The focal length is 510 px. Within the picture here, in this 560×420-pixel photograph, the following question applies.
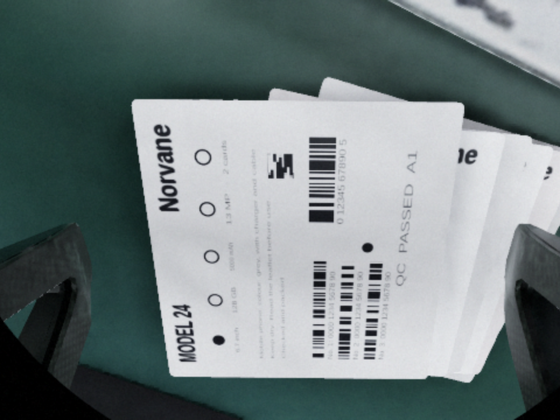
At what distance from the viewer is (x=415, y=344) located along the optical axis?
5.35 inches

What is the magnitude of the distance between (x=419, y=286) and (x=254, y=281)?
0.137 feet

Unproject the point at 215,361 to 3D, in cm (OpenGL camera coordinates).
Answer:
(-1.8, -4.2, -14.2)

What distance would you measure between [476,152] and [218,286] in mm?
71

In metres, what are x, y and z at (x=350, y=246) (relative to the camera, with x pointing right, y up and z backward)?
(0.017, -0.009, -0.124)

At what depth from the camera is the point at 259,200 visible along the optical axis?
4.74 inches

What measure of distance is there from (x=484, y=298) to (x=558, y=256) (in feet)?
0.18

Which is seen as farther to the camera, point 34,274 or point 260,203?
point 260,203

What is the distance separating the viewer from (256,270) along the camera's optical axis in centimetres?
12.9

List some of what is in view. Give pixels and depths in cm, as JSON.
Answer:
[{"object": "white label card", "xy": [343, 267], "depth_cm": 12.7}]

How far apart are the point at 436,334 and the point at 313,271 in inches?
1.59

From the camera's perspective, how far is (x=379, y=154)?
0.11m

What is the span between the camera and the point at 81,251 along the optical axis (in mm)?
112

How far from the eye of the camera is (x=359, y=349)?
138 mm

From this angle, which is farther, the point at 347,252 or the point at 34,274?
the point at 347,252

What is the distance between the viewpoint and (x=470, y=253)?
12.6cm

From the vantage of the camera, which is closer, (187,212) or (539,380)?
(539,380)

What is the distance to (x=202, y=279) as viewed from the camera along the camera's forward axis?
5.15 inches
